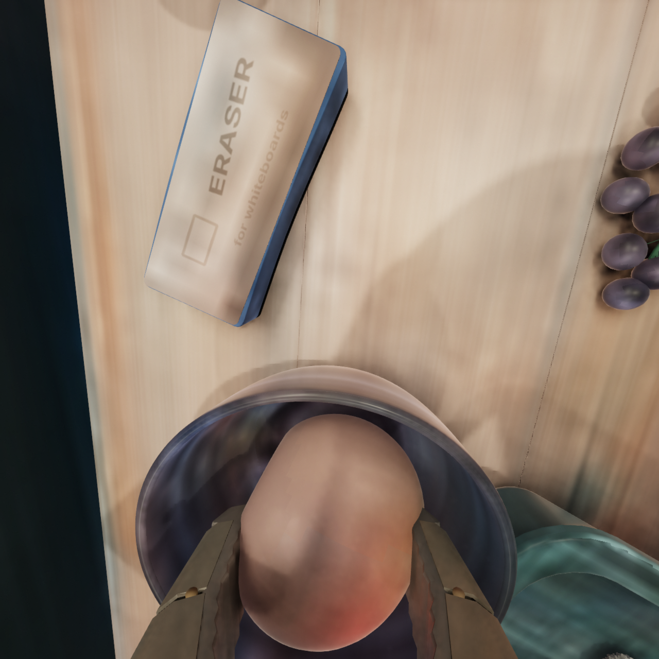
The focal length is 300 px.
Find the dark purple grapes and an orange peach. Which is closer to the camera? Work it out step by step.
Dark purple grapes: pixel (645, 277), depth: about 14.2 cm
Orange peach: pixel (337, 474), depth: about 10.4 cm
Compare the depths: 10.4 < 14.2
Closer: orange peach
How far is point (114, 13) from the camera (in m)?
0.154
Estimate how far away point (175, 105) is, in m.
0.161
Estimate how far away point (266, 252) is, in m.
0.143
